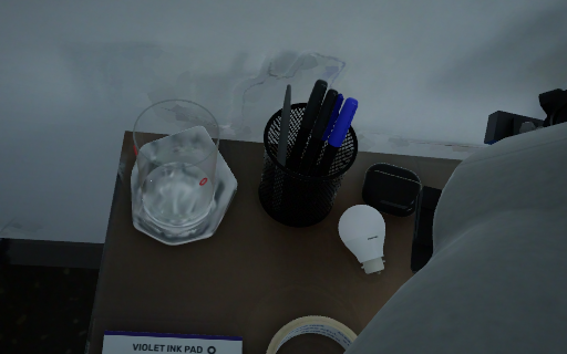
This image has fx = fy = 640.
### In the real world, how wide is the clear container near [182, 189], in centimeters?
approximately 6.6 cm

### Let me check the distance from the tape roll near [306, 325] to the black mesh pen holder near [316, 217]. (Unit: centimeters)
approximately 11.6 cm

